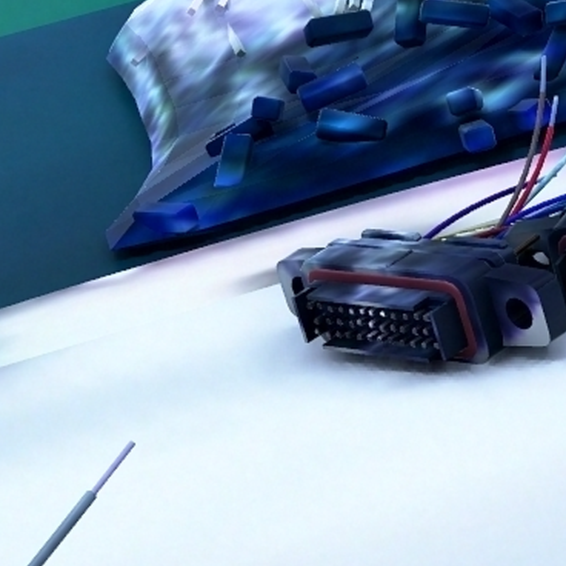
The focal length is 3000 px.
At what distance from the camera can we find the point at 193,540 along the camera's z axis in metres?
0.667

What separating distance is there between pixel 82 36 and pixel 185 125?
0.880ft

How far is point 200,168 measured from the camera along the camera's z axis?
3.431ft

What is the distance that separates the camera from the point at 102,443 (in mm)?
741

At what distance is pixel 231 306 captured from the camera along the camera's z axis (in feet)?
2.689

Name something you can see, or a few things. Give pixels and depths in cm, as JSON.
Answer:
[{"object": "connector", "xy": [416, 292], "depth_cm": 73.1}]

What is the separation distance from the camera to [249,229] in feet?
3.346

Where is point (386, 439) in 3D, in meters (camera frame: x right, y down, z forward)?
(0.024, 0.036, 0.698)

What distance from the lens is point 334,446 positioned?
701 millimetres

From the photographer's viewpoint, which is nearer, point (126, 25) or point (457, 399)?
point (457, 399)

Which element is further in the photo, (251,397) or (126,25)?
(126,25)

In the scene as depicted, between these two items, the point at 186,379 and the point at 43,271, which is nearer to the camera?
the point at 186,379

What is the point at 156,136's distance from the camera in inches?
45.09

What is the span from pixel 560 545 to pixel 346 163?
1.394 ft

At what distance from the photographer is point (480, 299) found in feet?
2.370

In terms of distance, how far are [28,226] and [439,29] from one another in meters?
0.167

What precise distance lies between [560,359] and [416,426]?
0.142 feet

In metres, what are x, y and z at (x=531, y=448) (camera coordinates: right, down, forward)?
(0.055, 0.037, 0.671)
